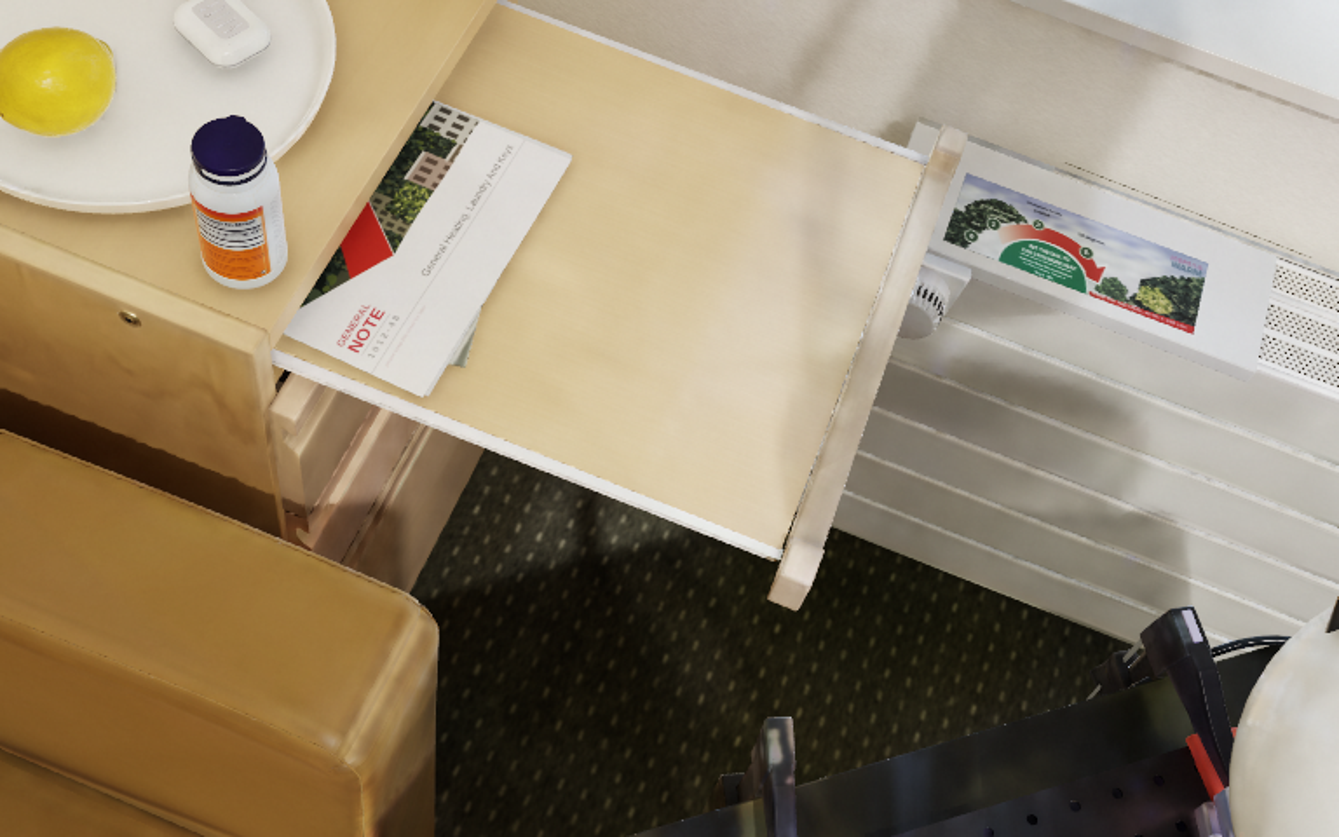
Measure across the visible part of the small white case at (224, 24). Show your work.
True size ≈ 4.4 cm
Edges: (199, 52), (243, 4)
Size in pixels = √((243 - 199)² + (52 - 4)²) = 65 px
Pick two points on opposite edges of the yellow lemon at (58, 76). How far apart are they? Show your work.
True size ≈ 6.5 cm
Edges: (58, 26), (58, 137)
Size in pixels = 137 - 26 = 111 px
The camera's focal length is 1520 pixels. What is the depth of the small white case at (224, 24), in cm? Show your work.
Depth = focal length × true size / size in pixels = 1520 × 4.4 / 65 = 102.9 cm
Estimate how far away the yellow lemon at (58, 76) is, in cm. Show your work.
Depth = focal length × true size / size in pixels = 1520 × 6.5 / 111 = 89.0 cm
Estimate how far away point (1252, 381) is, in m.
1.146
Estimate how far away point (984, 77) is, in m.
1.169
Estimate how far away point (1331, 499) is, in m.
1.221
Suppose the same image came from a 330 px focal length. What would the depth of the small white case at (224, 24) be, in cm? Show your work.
Depth = focal length × true size / size in pixels = 330 × 4.4 / 65 = 22.3 cm
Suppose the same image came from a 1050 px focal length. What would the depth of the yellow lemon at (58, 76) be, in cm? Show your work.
Depth = focal length × true size / size in pixels = 1050 × 6.5 / 111 = 61.5 cm
